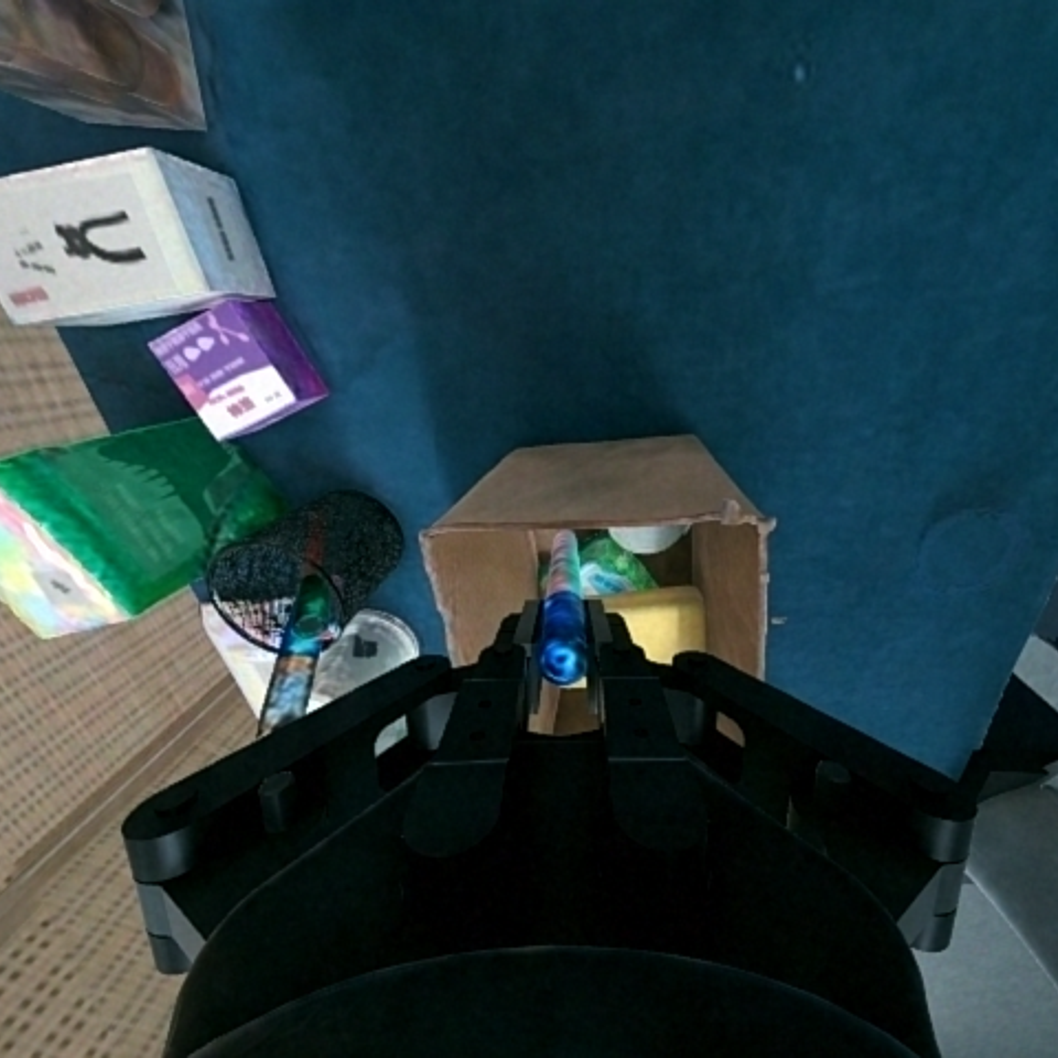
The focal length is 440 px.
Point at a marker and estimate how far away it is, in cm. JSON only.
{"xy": [560, 563], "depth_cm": 20.7}
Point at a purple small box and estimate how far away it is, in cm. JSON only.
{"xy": [214, 373], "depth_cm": 27.3}
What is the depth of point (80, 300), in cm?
24.5
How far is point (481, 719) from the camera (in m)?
0.08
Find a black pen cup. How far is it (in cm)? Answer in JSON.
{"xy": [373, 543], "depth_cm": 31.1}
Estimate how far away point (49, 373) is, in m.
0.74
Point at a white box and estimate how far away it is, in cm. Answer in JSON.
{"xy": [128, 219], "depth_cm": 22.6}
